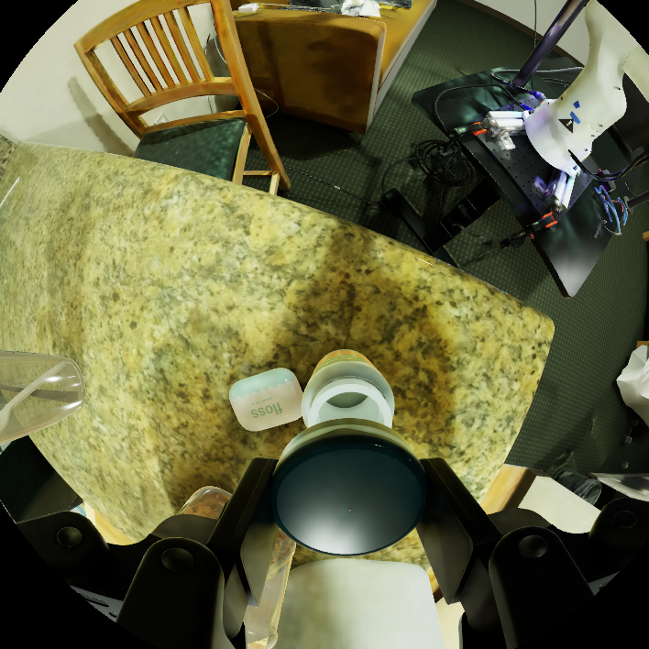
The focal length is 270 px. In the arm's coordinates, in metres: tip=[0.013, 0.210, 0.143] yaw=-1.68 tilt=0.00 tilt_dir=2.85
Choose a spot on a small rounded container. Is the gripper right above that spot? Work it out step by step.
Small rounded container: at (277, 391)
Spot straight below the gripper: (341, 382)
Gap right in the image ≈ -0.048 m
Gap up in the image ≈ -0.005 m
Image right, in the arm's axes = (cos(yaw), sin(yaw)) = (cos(-1.68), sin(-1.68)) = (-0.109, -0.994)
Image up, in the arm's axes = (-sin(yaw), cos(yaw)) = (0.994, -0.109)
Move = gap right × image right + gap up × image up = -0.048 × (-0.109, -0.994) + (-0.005) × (0.994, -0.109) = (0.000, 0.048) m
Target = tip + move = (0.013, 0.210) + (0.000, 0.048) = (0.013, 0.258) m
Length of the move = √(0.000² + 0.048²) = 0.048 m
Lined up (within 0.02 m)? 0.048 ≥ 0.02, so no
